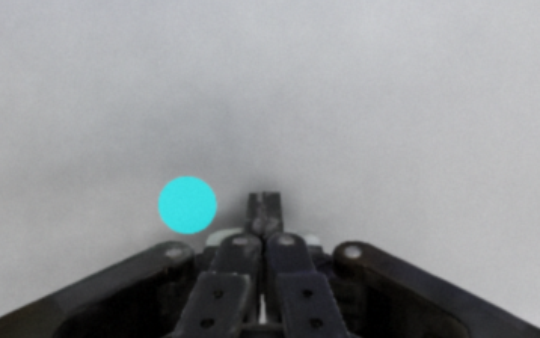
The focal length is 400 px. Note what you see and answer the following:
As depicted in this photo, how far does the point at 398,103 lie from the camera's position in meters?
0.16

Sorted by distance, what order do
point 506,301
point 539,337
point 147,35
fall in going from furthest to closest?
point 506,301 → point 147,35 → point 539,337

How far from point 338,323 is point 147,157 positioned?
4.26 inches

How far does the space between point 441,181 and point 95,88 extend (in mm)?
144

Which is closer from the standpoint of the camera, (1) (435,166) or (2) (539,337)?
(2) (539,337)

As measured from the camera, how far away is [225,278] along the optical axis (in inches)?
3.78

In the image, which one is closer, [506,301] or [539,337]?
[539,337]

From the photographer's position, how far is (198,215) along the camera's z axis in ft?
0.55

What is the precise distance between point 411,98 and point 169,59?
9.8cm

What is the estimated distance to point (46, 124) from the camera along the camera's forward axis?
0.16 m

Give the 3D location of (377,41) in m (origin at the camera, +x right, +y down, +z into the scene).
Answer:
(0.043, -0.051, 0.157)

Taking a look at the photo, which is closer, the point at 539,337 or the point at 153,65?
the point at 539,337

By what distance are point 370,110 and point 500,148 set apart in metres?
0.06

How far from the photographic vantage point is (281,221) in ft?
0.45

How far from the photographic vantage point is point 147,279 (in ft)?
0.34

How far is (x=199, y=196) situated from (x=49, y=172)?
0.202ft

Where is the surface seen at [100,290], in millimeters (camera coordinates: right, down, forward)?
(-40, 29, 98)

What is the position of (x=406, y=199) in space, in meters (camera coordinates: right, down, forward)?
(0.056, 0.012, 0.168)

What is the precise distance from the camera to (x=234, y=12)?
0.507ft

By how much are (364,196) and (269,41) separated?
0.242 feet

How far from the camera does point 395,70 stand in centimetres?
15.9

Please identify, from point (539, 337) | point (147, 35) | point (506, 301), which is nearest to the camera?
point (539, 337)

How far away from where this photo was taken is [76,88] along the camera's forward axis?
0.518 feet
